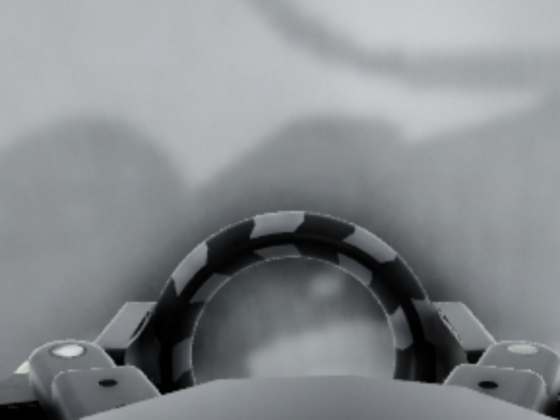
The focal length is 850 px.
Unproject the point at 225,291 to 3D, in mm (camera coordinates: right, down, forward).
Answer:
(-12, 18, 188)

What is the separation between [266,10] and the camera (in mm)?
180

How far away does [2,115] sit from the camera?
18.4 centimetres

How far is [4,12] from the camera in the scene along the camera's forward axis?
0.181 meters

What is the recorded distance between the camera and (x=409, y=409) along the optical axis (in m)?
0.047

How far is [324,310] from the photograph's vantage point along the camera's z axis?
18.8 cm

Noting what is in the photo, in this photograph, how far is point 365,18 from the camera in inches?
7.10

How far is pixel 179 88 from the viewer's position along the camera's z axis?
0.183 metres

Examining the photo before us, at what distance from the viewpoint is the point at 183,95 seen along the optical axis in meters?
0.183

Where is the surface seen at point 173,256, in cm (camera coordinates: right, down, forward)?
(-2.3, 1.0, 18.7)

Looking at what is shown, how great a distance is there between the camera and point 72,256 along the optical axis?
0.614 feet

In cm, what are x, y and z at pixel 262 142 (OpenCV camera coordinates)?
(-0.4, -1.5, 18.4)
